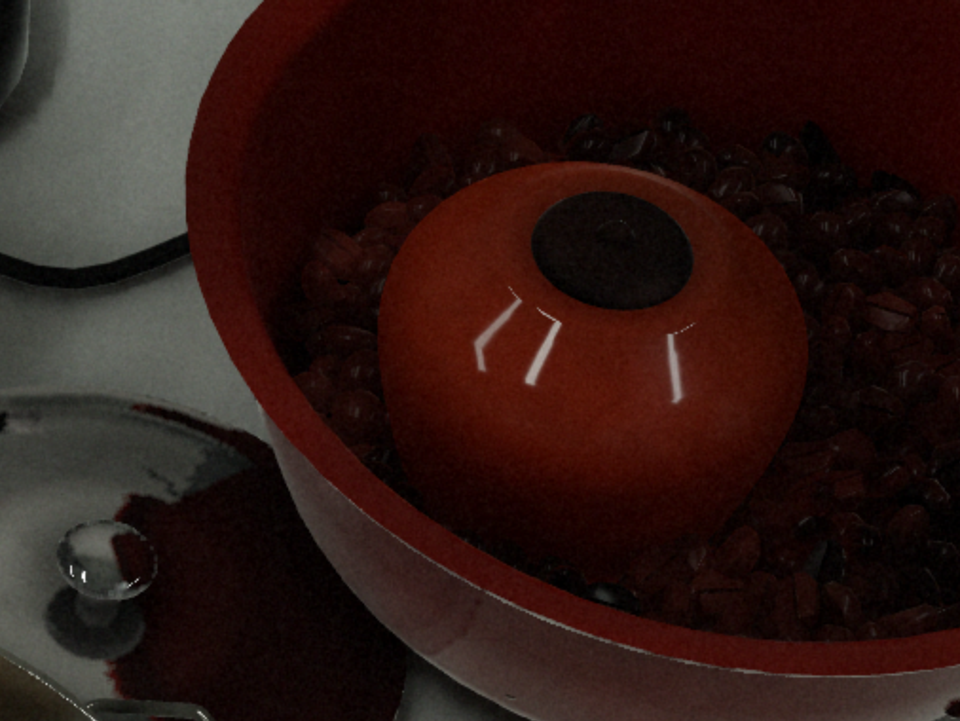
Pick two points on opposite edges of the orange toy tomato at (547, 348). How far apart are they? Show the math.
Physical size ≈ 6.2 cm
Edges: (387, 278), (777, 449)
Apparent size = sqrt((777 - 387)^2 + (449 - 278)^2) = 426 px
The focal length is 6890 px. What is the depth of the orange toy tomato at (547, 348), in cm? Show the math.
Distance from the camera = focal length * physical size / apparent size = 6890 * 6.2 / 426 = 100.3 cm
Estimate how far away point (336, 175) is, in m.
1.051
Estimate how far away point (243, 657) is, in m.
1.005
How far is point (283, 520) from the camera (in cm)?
102.9
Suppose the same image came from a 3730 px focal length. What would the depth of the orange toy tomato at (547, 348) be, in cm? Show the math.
Distance from the camera = focal length * physical size / apparent size = 3730 * 6.2 / 426 = 54.3 cm
